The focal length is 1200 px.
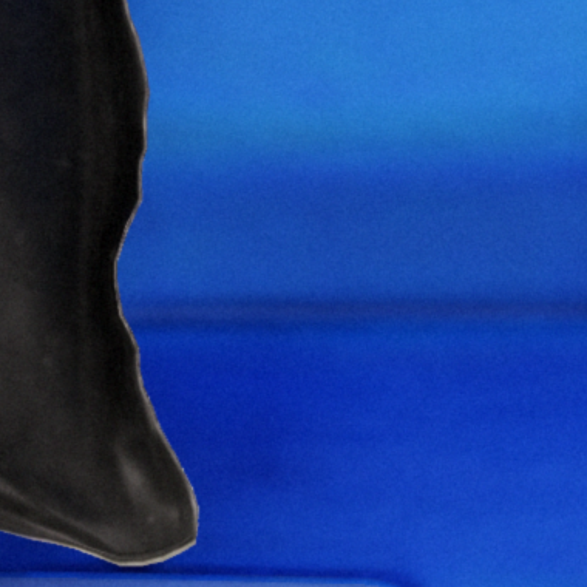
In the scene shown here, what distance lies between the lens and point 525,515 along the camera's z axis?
192 mm

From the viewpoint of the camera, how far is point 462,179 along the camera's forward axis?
0.22 meters

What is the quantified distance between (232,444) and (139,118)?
0.231 ft

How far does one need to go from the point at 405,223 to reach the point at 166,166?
4.6 cm

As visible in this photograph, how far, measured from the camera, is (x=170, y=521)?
0.16 metres

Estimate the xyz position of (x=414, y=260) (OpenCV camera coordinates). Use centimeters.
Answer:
(2.3, -0.6, 22.7)

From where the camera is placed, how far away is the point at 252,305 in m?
0.24

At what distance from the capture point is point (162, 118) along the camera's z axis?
0.728 ft

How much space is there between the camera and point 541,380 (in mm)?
214

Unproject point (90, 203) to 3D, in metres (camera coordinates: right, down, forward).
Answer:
(-0.028, -0.012, 0.167)

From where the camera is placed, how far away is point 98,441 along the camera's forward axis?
160mm

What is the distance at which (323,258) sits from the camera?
0.23 meters

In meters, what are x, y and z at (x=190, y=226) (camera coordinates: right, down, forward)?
(-0.019, -0.013, 0.231)

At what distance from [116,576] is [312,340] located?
0.06m

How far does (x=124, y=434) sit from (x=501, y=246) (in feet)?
0.30

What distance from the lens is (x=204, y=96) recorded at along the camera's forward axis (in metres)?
0.22
